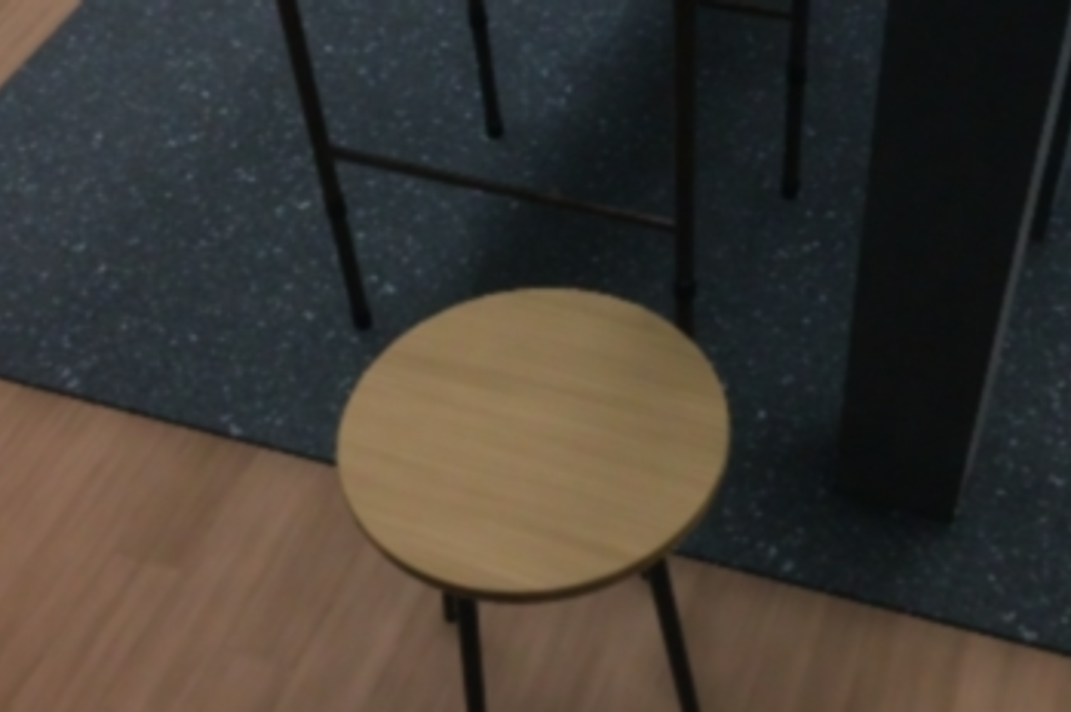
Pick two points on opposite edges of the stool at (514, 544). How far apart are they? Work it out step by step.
Real size ~ 25.9 cm
Edges: (398, 569), (711, 502)
Size in the image = sqrt((711 - 398)**2 + (569 - 502)**2) = 320 px
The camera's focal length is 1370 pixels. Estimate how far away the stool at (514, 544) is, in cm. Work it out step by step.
Depth = focal length * real size / size in the image = 1370 * 25.9 / 320 = 110.9 cm
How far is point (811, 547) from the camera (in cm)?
158.6
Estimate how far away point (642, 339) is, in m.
1.234
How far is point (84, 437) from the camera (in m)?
1.845
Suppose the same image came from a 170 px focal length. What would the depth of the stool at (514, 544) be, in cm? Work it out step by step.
Depth = focal length * real size / size in the image = 170 * 25.9 / 320 = 13.8 cm
